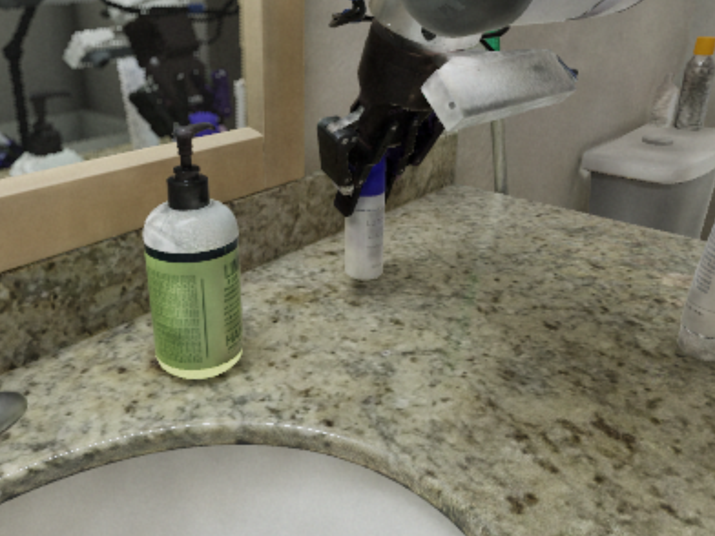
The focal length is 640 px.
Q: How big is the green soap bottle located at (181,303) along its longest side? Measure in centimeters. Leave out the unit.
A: 12.6
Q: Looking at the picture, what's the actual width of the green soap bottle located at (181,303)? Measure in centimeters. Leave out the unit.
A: 6.4
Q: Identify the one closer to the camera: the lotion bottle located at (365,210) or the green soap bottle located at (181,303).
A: green soap bottle
